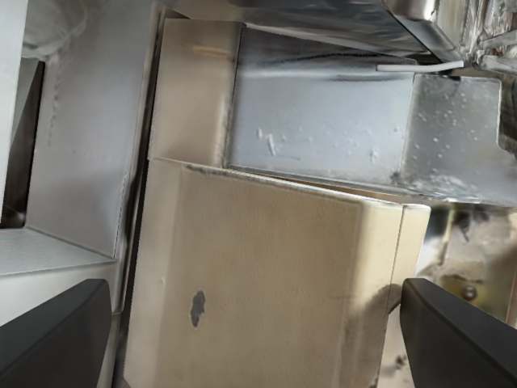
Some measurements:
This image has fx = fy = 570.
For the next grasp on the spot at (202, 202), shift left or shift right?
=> left
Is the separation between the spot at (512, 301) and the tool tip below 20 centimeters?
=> yes
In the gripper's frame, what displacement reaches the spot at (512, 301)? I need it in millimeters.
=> 70 millimeters right, 20 millimeters down, 34 millimeters forward
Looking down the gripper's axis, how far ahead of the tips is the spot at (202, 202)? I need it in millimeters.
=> 39 millimeters
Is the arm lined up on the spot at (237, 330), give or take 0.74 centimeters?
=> no
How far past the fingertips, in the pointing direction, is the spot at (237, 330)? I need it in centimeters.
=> 1.6 centimeters
